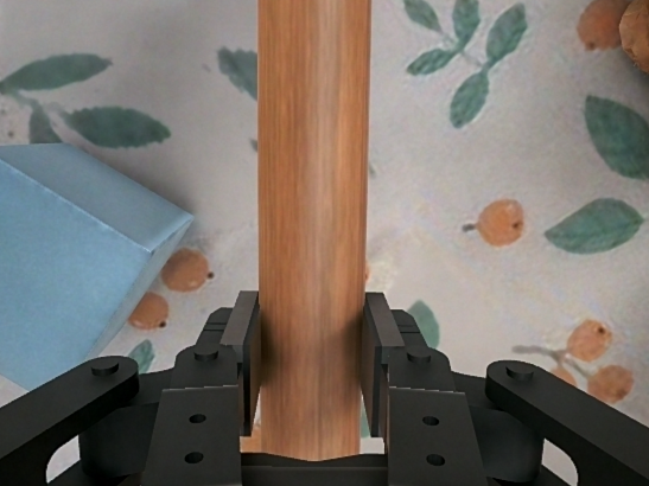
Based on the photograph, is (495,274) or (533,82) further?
(495,274)

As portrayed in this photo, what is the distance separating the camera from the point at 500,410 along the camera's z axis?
0.105 meters

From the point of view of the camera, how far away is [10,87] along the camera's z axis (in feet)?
0.791

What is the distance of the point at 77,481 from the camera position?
0.343ft

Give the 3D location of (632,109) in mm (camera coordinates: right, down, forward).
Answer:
(141, -61, 254)

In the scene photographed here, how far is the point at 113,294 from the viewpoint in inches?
7.67

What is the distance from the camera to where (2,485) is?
0.081 meters

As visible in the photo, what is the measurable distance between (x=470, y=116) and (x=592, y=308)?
0.378ft

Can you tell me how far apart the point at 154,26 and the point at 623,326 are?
0.266 m

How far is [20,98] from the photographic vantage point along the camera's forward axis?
24.3 centimetres

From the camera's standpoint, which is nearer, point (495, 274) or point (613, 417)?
point (613, 417)

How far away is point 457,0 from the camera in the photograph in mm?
238

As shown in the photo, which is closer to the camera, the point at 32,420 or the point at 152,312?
the point at 32,420

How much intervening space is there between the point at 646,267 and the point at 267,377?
21.8 centimetres

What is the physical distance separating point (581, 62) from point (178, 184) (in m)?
0.191

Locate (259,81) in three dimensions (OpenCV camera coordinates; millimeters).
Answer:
(-15, -38, 127)

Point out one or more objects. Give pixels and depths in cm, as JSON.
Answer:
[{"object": "wooden rod", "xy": [309, 424], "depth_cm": 14.1}, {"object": "blue cube", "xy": [38, 236], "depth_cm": 18.8}]

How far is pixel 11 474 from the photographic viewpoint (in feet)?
0.269
